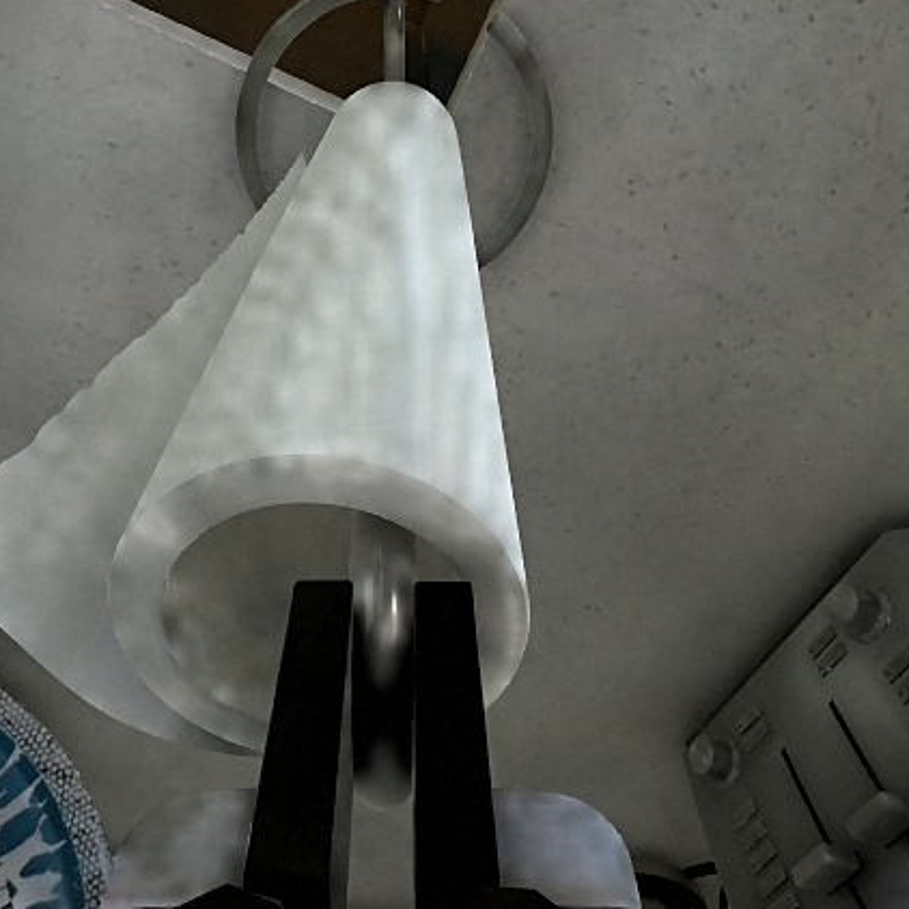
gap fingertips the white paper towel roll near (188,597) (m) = 0.036
